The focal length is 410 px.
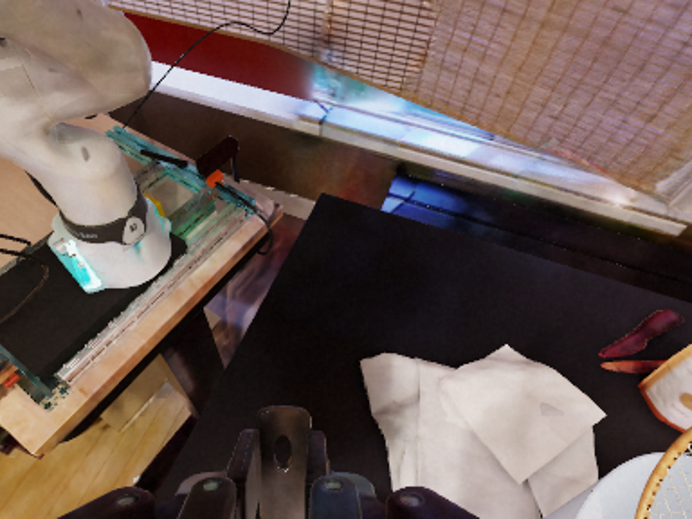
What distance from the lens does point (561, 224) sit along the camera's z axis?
1343 mm

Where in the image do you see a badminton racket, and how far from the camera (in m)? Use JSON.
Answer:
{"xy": [649, 491], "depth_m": 0.303}

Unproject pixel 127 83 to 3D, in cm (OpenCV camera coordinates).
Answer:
(-24.7, -19.8, 44.4)

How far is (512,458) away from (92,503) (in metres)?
0.613

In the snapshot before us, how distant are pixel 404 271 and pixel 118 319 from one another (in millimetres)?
510

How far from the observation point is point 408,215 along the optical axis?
130.5 centimetres

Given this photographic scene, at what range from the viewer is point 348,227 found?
33.33 inches

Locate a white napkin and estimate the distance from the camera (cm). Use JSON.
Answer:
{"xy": [503, 415], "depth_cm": 62.0}

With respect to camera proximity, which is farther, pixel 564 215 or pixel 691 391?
pixel 564 215

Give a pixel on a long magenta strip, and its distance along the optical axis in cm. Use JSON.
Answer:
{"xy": [642, 332], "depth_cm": 76.0}

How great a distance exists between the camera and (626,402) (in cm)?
68.6

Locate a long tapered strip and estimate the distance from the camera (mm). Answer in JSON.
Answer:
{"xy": [633, 366], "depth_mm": 719}

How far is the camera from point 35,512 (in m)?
1.093

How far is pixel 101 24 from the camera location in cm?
40.3

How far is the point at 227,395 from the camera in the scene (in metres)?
0.618

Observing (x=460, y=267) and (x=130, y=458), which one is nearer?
(x=460, y=267)

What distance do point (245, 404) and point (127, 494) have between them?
0.555 meters

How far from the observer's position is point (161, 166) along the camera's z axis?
33.92 inches

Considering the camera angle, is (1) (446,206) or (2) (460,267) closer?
(2) (460,267)

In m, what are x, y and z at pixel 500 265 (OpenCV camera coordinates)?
(0.292, 0.012, 0.826)

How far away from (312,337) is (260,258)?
1067 millimetres
